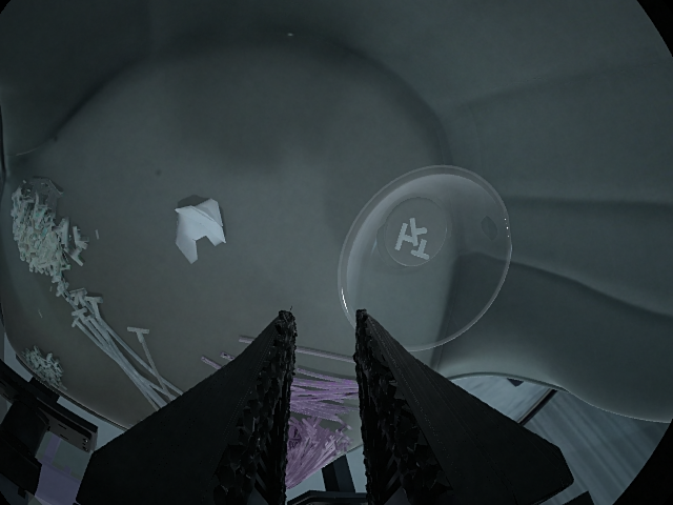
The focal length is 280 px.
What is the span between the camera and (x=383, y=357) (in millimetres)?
62

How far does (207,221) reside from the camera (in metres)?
0.15

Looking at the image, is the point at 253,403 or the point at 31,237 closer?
the point at 253,403

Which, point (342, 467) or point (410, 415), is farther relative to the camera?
point (342, 467)

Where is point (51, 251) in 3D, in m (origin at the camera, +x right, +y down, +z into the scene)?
(-0.197, 0.000, 0.125)

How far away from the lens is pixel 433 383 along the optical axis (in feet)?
0.16

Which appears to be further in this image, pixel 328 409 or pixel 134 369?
pixel 328 409

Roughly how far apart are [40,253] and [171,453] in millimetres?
203

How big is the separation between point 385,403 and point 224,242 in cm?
13.4

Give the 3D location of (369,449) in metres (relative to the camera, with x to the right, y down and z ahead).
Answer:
(0.009, 0.055, 0.065)

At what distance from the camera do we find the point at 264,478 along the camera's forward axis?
6.0cm

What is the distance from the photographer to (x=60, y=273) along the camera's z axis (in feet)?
0.45

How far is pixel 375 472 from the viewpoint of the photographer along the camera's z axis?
0.06m

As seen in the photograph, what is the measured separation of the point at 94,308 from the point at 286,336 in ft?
0.59

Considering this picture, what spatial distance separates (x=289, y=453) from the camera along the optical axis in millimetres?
213

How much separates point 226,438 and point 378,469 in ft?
0.17

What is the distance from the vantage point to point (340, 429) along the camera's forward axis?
0.805ft
